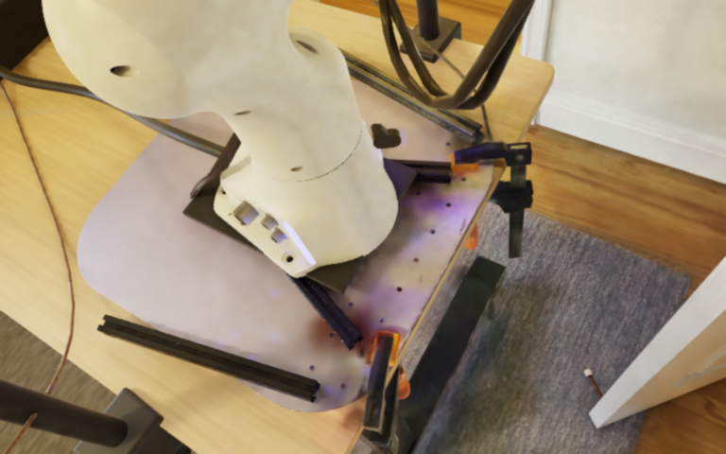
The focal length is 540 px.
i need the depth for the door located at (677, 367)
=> ~0.811 m.
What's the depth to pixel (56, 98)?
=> ~0.876 m.
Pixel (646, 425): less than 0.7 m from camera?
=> No.
